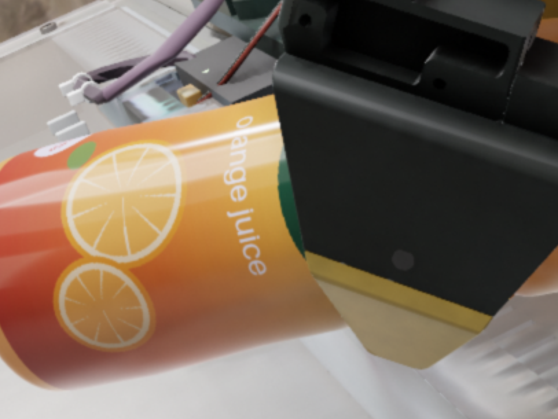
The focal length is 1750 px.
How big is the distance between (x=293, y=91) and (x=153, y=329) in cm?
11.2

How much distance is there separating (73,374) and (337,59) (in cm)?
14.3

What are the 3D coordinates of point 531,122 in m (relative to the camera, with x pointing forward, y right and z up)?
(0.301, 0.044, 0.015)

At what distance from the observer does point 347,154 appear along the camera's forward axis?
1.011ft

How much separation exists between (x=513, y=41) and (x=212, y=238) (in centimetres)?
11.3

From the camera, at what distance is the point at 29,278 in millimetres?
407

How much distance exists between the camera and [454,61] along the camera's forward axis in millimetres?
301

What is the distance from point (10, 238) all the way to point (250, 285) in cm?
6.2

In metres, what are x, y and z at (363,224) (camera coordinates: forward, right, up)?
(0.314, 0.015, -0.003)

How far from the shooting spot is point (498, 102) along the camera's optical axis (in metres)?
0.30

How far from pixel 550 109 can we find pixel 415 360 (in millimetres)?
69

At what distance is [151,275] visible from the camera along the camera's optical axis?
1.296ft

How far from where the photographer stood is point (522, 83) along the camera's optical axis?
0.974 feet

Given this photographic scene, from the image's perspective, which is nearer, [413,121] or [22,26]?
[413,121]

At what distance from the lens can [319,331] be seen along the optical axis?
40.1 centimetres

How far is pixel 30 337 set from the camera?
1.354 ft

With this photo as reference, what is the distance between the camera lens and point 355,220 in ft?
1.03

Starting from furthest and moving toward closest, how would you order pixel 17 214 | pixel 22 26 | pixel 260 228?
1. pixel 22 26
2. pixel 17 214
3. pixel 260 228

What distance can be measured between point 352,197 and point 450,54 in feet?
0.10

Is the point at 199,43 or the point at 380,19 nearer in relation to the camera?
the point at 380,19

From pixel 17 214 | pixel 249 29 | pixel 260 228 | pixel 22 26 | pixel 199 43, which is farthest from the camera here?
pixel 22 26

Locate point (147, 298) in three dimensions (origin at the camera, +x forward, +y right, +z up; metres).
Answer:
(0.397, -0.030, -0.020)
